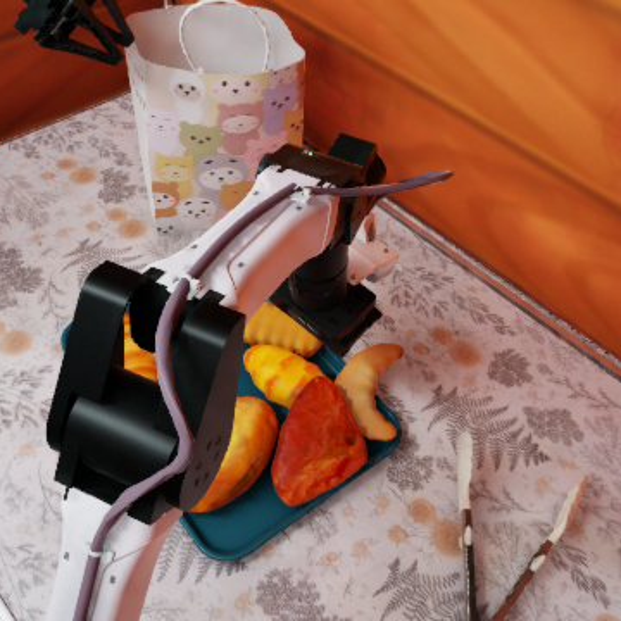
The reddish pastry @ (332, 437) is approximately 10 cm in width.
The range from the camera to the tan bread @ (375, 425) is 81 cm.
Between the tan bread @ (375, 425) and the reddish pastry @ (332, 437), the distance is 6 cm.
